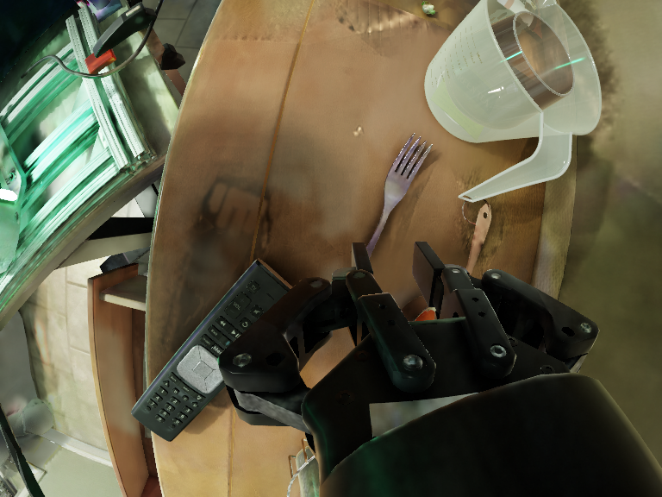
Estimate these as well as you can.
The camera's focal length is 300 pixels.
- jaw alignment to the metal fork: 1.0 inches right and 1.0 inches up
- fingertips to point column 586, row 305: 8.7 inches right, 2.5 inches down and 0.8 inches forward
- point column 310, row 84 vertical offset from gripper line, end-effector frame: 4.4 inches up
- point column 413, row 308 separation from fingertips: 3.7 inches
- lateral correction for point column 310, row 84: left
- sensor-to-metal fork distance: 9.7 inches
